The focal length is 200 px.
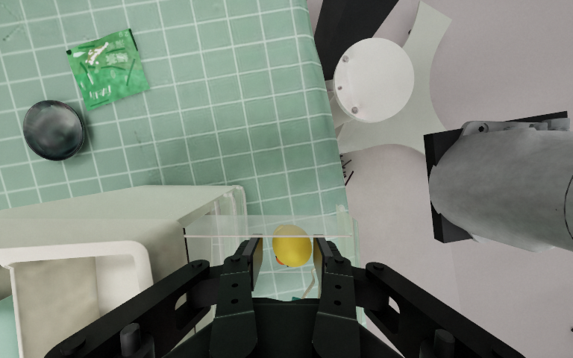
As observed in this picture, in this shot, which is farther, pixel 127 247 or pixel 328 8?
pixel 328 8

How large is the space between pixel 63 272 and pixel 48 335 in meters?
0.03

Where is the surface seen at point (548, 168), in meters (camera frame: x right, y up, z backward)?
(0.243, 0.009, -0.189)

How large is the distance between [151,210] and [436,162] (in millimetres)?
362

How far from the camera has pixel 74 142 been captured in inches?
11.91

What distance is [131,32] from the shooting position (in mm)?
295

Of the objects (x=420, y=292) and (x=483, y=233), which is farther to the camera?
(x=483, y=233)

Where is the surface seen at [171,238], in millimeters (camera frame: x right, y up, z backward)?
(-64, -33, -114)

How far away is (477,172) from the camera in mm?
250

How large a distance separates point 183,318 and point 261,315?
0.05m

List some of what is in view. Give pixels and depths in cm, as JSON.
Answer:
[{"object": "green packet", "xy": [110, 62], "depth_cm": 29.2}]

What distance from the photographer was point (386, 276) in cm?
9.5

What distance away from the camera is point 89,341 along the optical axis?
6.0 centimetres

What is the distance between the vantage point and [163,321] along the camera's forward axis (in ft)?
0.26

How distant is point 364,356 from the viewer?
2.26 inches

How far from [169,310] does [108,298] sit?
7.9 centimetres

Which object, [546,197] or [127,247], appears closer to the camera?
[127,247]

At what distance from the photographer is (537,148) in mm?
210
